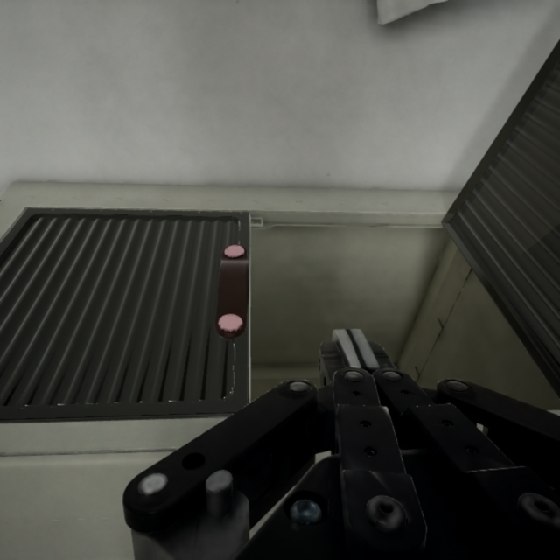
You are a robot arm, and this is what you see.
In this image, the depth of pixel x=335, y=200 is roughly 378mm.
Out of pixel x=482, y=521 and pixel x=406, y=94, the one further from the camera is pixel x=406, y=94.
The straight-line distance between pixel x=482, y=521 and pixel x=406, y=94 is 349mm.
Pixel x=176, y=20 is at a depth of 297mm.
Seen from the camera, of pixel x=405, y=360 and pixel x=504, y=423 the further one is pixel x=405, y=360.
